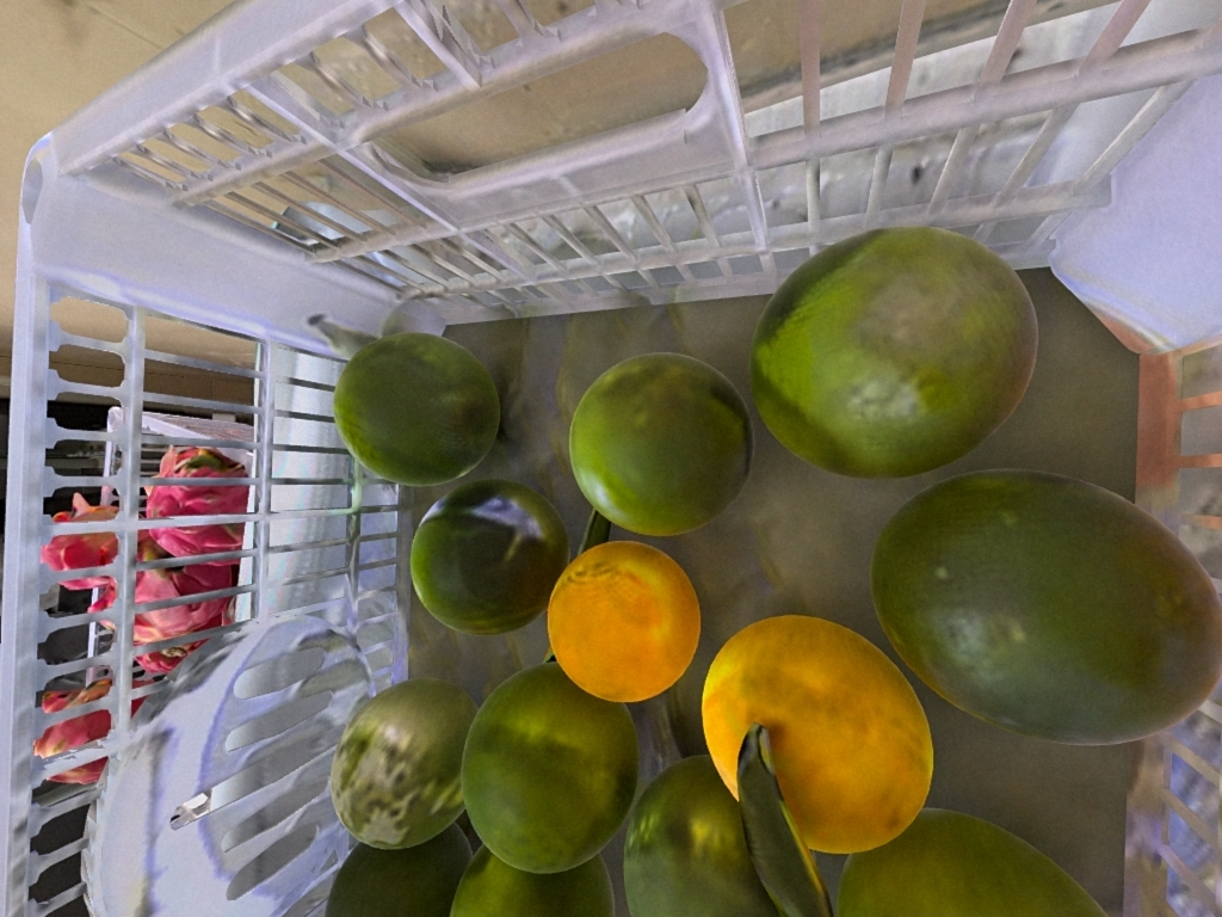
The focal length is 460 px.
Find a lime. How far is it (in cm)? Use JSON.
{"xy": [1020, 564], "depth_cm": 8.8}
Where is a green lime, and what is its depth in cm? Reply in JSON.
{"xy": [697, 434], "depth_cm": 12.1}
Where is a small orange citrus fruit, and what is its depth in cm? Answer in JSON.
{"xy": [636, 596], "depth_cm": 13.6}
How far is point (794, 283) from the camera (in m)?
0.110
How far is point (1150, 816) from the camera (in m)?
0.116
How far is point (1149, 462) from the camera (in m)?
0.119
